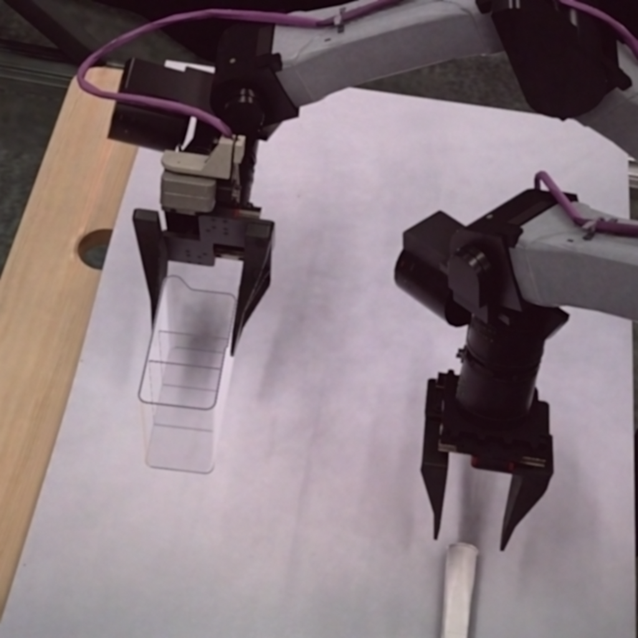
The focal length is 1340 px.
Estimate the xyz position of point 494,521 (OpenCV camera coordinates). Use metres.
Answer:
(0.147, 0.170, 1.129)

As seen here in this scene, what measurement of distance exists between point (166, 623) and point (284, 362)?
268 millimetres

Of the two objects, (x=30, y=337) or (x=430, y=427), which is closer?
(x=430, y=427)

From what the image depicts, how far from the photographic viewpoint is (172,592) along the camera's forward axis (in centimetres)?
107.1

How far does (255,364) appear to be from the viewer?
1.207m

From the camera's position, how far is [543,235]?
87.4cm

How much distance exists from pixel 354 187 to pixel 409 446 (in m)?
0.301

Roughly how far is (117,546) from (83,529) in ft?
0.106

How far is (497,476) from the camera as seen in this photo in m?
1.155

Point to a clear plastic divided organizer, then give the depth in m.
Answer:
(164, 395), 1.109 m

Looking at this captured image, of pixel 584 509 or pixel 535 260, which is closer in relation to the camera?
pixel 535 260

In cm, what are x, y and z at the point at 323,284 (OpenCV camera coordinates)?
(0.4, -3.3, 126.6)

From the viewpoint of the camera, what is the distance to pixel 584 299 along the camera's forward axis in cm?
86.6

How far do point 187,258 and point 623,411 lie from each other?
41.2cm

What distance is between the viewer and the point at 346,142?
4.519 ft

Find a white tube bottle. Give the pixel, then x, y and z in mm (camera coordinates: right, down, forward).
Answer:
(456, 610), at (108, 229, 1057)

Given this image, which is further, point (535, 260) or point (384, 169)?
point (384, 169)

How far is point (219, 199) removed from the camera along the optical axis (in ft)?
3.383

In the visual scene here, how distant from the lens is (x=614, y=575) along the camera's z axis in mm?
1108
